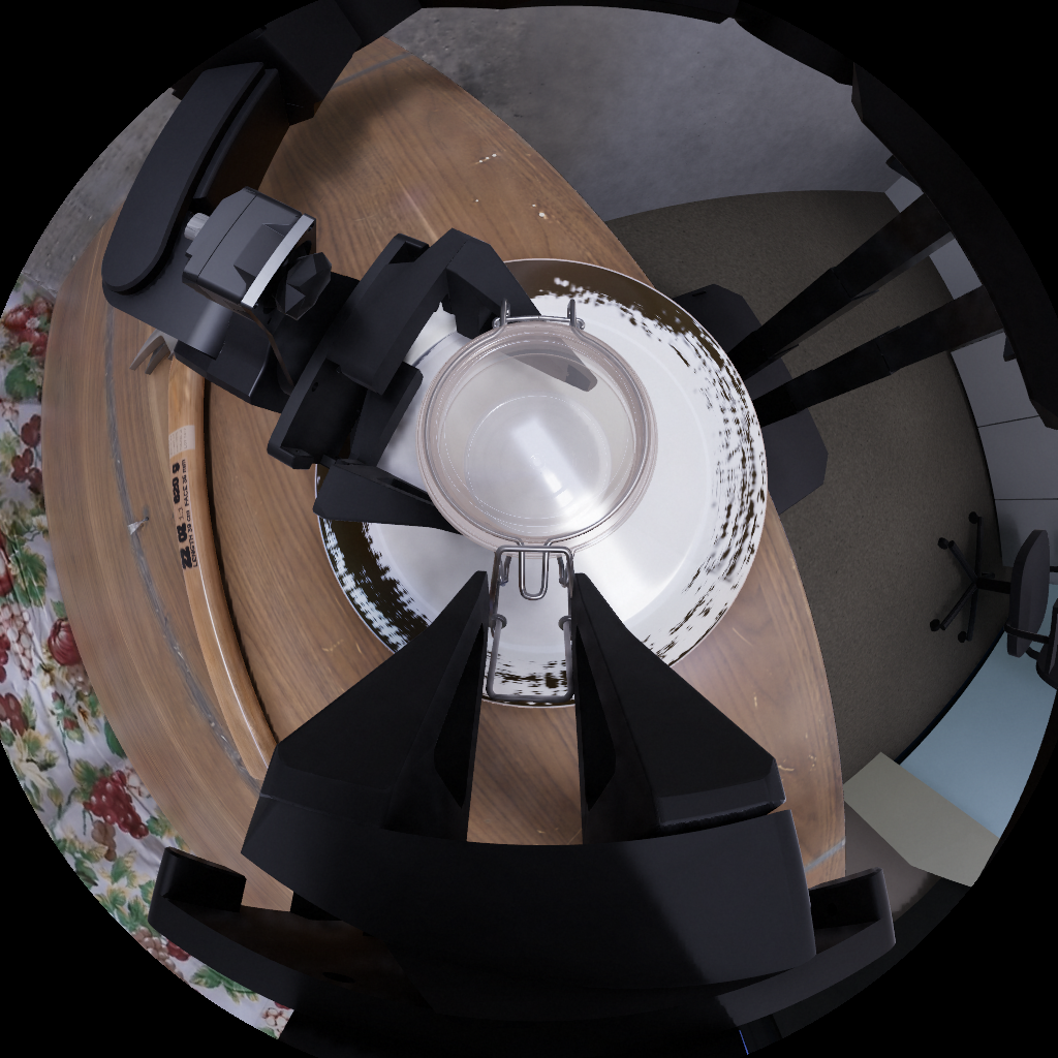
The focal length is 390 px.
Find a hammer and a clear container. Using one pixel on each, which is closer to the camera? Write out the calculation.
Hammer: pixel (192, 526), depth ≈ 20.1 cm
Clear container: pixel (496, 463), depth ≈ 11.2 cm
Compare the depths: 11.2 < 20.1
Closer to the camera: clear container
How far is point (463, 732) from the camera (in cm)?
8.8
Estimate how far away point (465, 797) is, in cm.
7.9
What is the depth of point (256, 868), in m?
0.24
